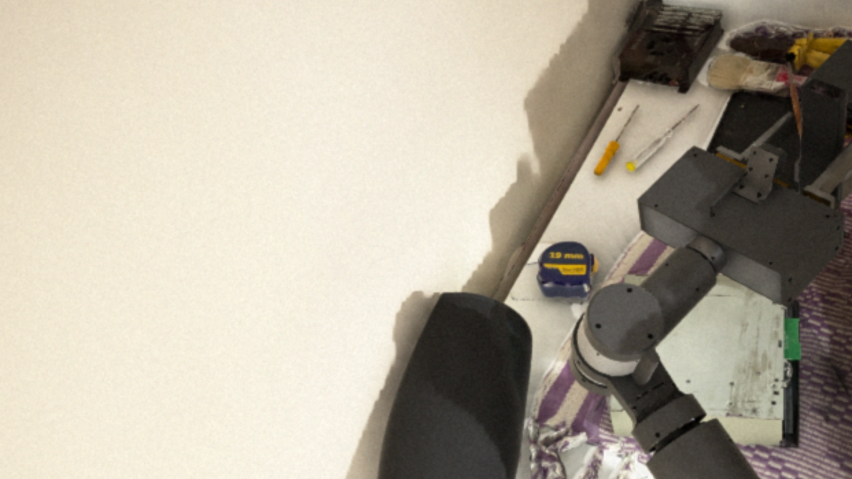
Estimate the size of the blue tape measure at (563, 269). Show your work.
True size ≈ 6.4 cm
Opposite edges: (539, 268), (596, 271)
Apparent size = √((596 − 539)² + (271 − 268)²) = 57 px
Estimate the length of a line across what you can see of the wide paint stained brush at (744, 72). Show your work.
True size ≈ 9.6 cm
Opposite edges: (709, 70), (788, 76)
Apparent size = √((788 − 709)² + (76 − 70)²) = 79 px
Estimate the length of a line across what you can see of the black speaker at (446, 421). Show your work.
True size ≈ 13.0 cm
Opposite edges: (391, 409), (522, 438)
Apparent size = √((522 − 391)² + (438 − 409)²) = 134 px
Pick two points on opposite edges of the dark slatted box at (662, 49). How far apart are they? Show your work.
True size ≈ 10.5 cm
Opposite edges: (627, 43), (707, 57)
Apparent size = √((707 − 627)² + (57 − 43)²) = 81 px
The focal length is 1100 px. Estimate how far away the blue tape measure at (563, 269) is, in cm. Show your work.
Depth = focal length × true size ÷ apparent size = 1100 × 6.4 ÷ 57 = 123.5 cm
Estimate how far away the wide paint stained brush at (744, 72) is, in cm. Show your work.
Depth = focal length × true size ÷ apparent size = 1100 × 9.6 ÷ 79 = 133.7 cm
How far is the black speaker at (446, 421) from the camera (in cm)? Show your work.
Depth = focal length × true size ÷ apparent size = 1100 × 13.0 ÷ 134 = 106.7 cm
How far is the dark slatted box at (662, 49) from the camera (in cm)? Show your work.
Depth = focal length × true size ÷ apparent size = 1100 × 10.5 ÷ 81 = 142.6 cm
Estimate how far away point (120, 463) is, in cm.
79.5
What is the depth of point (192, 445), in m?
0.86
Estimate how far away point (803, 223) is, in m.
0.93
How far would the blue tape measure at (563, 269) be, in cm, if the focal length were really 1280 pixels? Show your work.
Depth = focal length × true size ÷ apparent size = 1280 × 6.4 ÷ 57 = 143.7 cm
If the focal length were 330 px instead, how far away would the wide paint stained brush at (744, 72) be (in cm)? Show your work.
Depth = focal length × true size ÷ apparent size = 330 × 9.6 ÷ 79 = 40.1 cm
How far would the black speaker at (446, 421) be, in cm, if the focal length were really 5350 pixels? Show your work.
Depth = focal length × true size ÷ apparent size = 5350 × 13.0 ÷ 134 = 519.0 cm
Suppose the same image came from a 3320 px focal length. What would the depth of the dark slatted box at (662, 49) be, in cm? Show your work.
Depth = focal length × true size ÷ apparent size = 3320 × 10.5 ÷ 81 = 430.4 cm
